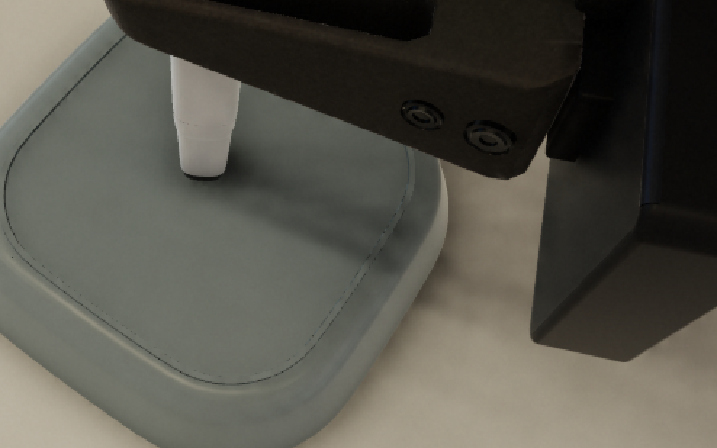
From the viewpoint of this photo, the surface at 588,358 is twenty-four centimetres away.
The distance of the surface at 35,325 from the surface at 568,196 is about fourteen centimetres.
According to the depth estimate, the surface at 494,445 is twenty-two centimetres from the camera.
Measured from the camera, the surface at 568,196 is twelve centimetres away.
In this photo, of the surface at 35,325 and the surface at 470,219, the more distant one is the surface at 470,219.
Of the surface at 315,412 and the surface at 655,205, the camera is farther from the surface at 315,412.
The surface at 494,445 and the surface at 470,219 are seven centimetres apart.
